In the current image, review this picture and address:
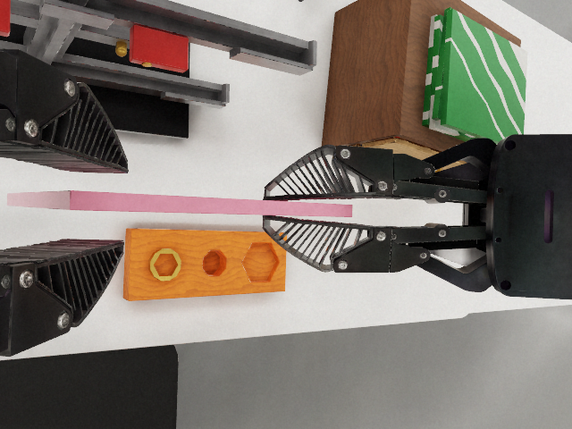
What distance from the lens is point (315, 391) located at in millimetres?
1543

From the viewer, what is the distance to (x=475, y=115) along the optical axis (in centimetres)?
49.6

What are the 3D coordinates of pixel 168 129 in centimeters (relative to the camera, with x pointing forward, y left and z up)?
(43.8, 11.4, 8.3)

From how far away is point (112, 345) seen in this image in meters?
0.417

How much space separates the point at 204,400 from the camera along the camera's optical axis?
1.297m

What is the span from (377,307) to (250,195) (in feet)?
0.819

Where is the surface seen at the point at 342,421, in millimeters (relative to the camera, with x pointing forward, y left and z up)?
(1616, -198, -728)

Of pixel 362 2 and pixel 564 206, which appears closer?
pixel 564 206

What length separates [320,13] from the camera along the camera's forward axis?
56.7cm

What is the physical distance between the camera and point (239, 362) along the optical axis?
136.6 centimetres

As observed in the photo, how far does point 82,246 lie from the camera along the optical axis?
0.166 m

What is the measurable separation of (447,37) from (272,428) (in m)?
1.303

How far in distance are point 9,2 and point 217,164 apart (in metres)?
0.266

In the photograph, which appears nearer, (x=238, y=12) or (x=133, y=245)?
(x=133, y=245)

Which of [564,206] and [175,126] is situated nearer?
[564,206]

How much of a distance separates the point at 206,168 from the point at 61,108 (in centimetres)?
33.5

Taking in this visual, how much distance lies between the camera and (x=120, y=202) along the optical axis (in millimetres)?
169
